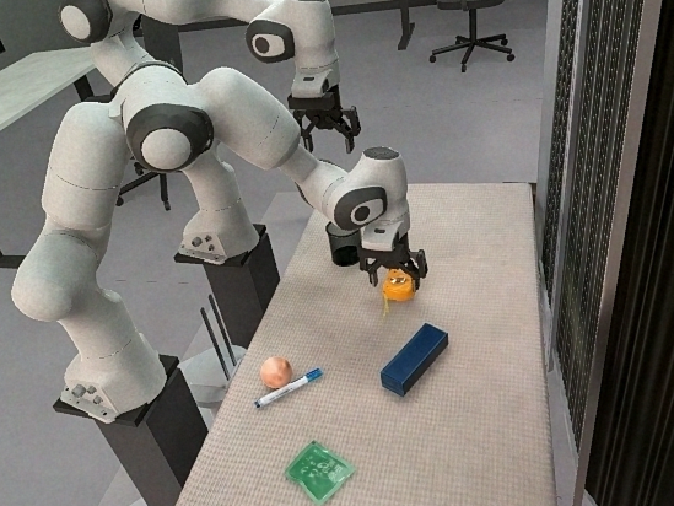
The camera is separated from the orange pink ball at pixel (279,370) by 110.4 centimetres.
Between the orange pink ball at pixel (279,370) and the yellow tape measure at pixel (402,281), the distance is 34.7 centimetres.
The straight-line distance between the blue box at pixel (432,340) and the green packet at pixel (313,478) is 34.4 centimetres.
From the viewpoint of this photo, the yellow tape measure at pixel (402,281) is 127.6 centimetres away.
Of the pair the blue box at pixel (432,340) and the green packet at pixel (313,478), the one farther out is the blue box.
